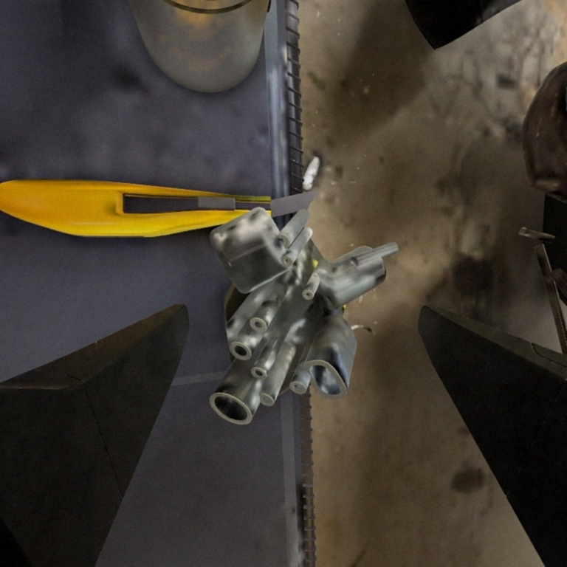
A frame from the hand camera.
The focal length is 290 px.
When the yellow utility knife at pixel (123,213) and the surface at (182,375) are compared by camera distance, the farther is the surface at (182,375).
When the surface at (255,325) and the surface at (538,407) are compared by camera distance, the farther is the surface at (255,325).
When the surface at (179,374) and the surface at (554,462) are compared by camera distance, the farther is the surface at (179,374).
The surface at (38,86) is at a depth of 13 cm.
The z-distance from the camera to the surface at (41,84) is 13 cm.
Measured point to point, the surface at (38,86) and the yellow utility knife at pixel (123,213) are 7 cm apart.
